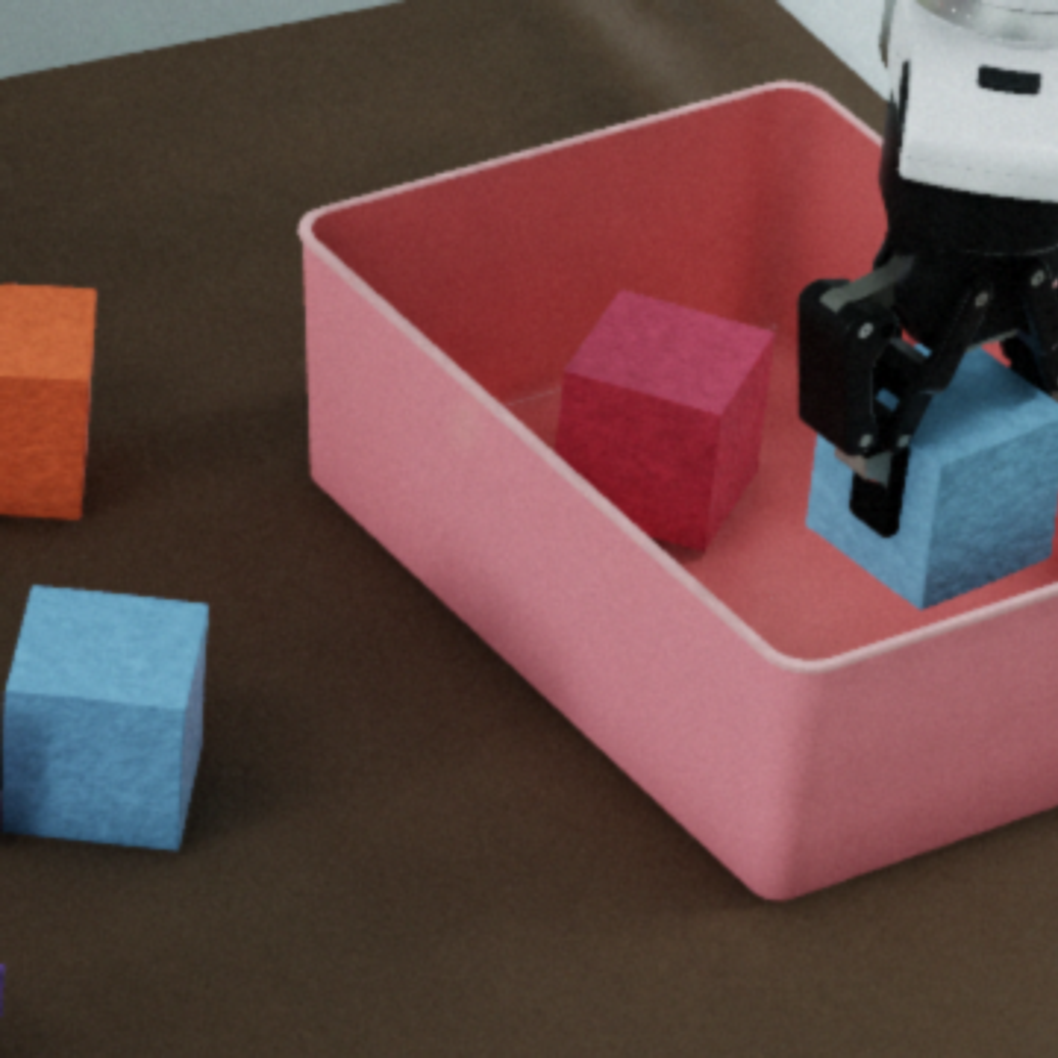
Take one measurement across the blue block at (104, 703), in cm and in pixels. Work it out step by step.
True size ≈ 8.6 cm
Endpoints: (90, 840), (116, 593)
Apparent size = √((116 − 90)² + (840 − 593)²) = 248 px
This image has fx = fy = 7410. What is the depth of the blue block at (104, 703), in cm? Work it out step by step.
Distance = focal length × true size ÷ apparent size = 7410 × 8.6 ÷ 248 = 257.0 cm
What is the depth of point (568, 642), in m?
2.619
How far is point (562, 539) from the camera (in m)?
2.597
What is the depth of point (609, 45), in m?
3.032
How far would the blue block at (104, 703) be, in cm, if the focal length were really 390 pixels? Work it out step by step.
Distance = focal length × true size ÷ apparent size = 390 × 8.6 ÷ 248 = 13.5 cm
